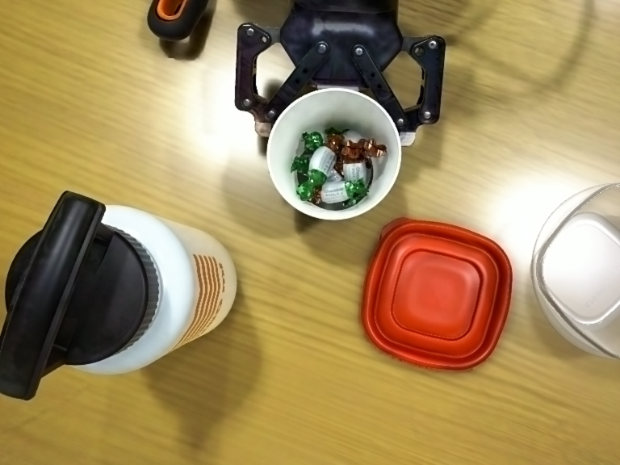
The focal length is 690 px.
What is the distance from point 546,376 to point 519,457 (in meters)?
0.067

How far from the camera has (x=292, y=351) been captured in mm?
553

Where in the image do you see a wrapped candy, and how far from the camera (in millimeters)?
(322, 166), 504 millimeters

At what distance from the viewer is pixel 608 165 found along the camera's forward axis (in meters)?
0.557

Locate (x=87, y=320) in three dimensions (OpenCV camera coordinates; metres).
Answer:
(-0.103, 0.040, 0.317)

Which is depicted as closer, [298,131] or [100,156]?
[298,131]

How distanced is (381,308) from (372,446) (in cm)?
11.0

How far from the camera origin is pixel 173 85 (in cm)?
56.8

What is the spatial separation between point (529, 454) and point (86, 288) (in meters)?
0.390

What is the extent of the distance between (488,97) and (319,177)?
168mm

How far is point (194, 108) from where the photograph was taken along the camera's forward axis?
567mm

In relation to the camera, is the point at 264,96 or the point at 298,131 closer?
the point at 298,131

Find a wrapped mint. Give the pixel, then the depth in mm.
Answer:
(333, 189), 499 mm

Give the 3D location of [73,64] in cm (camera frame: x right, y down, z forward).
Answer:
(-19.7, -14.0, 57.1)

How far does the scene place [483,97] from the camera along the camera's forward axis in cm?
56.3

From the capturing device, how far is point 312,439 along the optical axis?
1.800ft

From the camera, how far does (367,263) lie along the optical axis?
55.6 centimetres

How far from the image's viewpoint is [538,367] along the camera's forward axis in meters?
0.549

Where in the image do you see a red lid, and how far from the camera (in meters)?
[431,322], 0.546 meters
